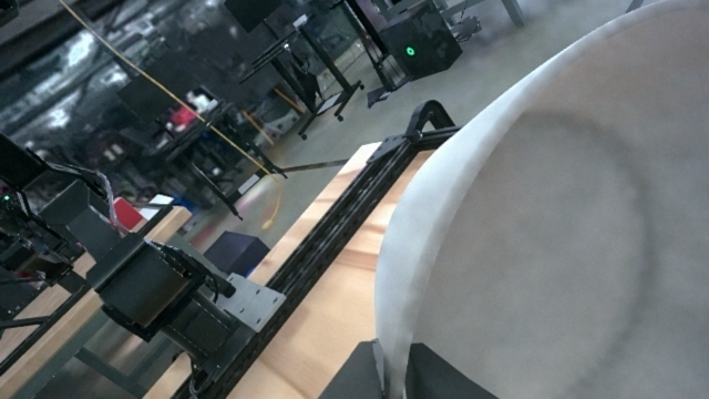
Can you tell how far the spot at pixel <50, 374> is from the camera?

48.8 inches.

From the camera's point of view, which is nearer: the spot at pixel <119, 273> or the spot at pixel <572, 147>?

The spot at pixel <572, 147>.

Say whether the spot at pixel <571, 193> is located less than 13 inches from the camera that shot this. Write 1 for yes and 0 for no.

1

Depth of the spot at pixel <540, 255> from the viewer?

6.6 inches.

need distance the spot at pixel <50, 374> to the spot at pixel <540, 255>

58.8 inches.

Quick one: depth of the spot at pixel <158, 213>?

61.7 inches.

